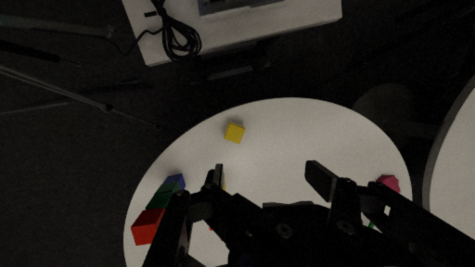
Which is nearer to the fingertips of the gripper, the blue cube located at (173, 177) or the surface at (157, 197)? surface at (157, 197)
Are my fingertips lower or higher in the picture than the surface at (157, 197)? higher
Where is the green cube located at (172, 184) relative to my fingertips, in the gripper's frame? left by 202 mm, down by 169 mm and forward by 236 mm
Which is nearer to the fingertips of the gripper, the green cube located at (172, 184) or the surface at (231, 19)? green cube located at (172, 184)
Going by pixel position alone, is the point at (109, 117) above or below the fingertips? above
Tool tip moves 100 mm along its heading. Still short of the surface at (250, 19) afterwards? yes
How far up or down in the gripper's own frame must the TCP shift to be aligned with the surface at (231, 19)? up by 290 mm
